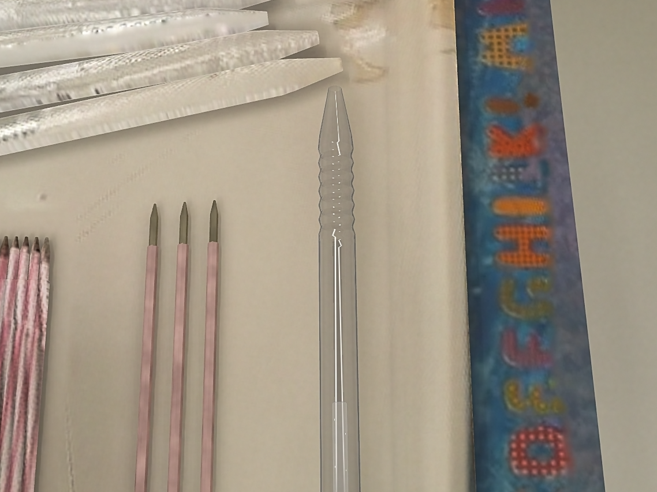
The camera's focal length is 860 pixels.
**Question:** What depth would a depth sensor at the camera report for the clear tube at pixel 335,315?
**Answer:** about 8.4 inches

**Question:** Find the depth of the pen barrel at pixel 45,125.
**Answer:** about 9.0 inches

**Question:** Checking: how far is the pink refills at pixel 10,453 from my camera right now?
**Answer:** about 8.3 inches

